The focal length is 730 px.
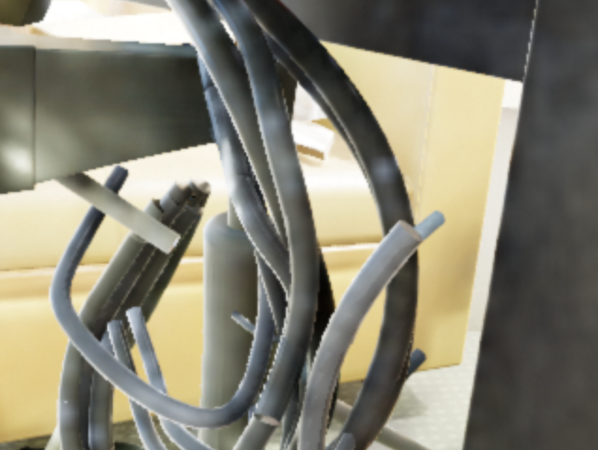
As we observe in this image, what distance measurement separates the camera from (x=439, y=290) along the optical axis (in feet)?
3.763

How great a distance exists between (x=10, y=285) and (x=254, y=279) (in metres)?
0.769

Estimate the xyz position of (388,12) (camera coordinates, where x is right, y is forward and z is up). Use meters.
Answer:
(0.023, 0.190, 0.054)

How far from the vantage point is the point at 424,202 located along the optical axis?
1.081 m

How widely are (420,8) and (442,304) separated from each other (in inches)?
39.92

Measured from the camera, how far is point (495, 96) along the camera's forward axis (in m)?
1.064

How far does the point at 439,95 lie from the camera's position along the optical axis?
1030 mm

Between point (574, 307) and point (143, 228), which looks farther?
point (143, 228)

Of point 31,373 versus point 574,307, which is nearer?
point 574,307

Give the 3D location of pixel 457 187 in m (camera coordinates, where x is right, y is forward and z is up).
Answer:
(0.242, 1.094, 0.057)

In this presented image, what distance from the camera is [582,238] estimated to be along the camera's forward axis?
0.478 feet

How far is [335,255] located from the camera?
1061 mm

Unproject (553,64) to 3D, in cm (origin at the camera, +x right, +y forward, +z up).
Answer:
(5.2, 14.5, 3.2)

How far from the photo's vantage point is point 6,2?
12.5cm

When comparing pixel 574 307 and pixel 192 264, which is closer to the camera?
pixel 574 307

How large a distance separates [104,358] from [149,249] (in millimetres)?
96

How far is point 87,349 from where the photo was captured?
17.4cm

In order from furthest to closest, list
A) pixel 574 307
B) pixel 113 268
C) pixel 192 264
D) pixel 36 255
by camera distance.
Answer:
pixel 192 264
pixel 36 255
pixel 113 268
pixel 574 307

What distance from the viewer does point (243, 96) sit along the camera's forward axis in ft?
0.484

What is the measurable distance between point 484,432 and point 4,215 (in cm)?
81.7

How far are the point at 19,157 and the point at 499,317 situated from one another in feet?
0.369

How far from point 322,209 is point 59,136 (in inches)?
33.89

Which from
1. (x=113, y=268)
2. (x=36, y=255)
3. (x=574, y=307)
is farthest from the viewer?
(x=36, y=255)
